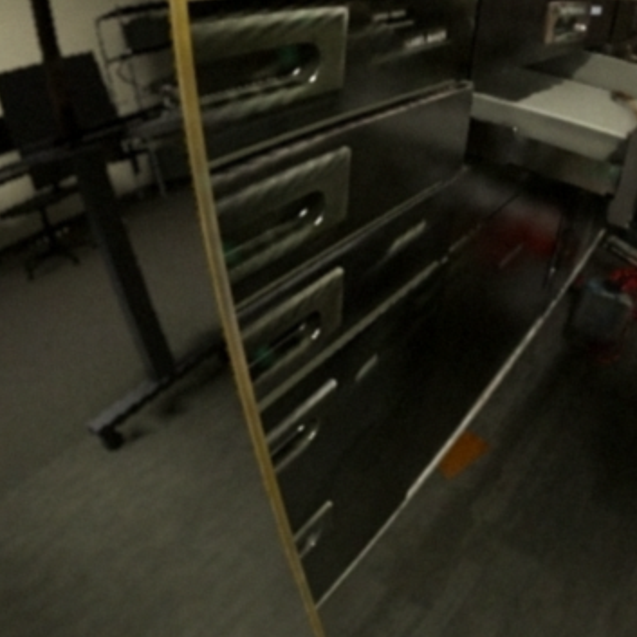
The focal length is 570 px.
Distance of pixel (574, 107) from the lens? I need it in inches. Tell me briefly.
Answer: The camera's distance to pixel (574, 107) comes out to 27.8 in.
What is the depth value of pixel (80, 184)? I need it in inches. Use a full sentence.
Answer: From the viewpoint of this photo, pixel (80, 184) is 5.9 in away.
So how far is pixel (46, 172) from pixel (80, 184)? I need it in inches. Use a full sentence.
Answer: The real-world distance between pixel (46, 172) and pixel (80, 184) is approximately 0.5 in.
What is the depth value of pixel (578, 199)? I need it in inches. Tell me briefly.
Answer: The distance between the lens and pixel (578, 199) is 39.9 in.
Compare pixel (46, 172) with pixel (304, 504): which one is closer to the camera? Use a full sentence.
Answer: Measured from the camera, the closer of pixel (46, 172) and pixel (304, 504) is pixel (46, 172).
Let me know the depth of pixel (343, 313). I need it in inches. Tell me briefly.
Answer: The depth of pixel (343, 313) is 17.1 in.
